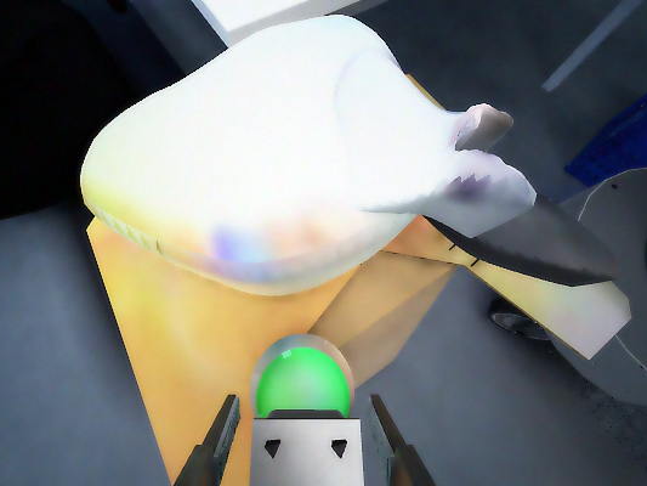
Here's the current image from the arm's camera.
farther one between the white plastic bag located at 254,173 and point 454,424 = Point 454,424
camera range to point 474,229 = 15.7 cm
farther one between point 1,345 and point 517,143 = Point 517,143
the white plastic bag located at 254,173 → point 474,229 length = 12.6 cm
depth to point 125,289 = 26.4 cm
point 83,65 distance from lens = 76.0 cm
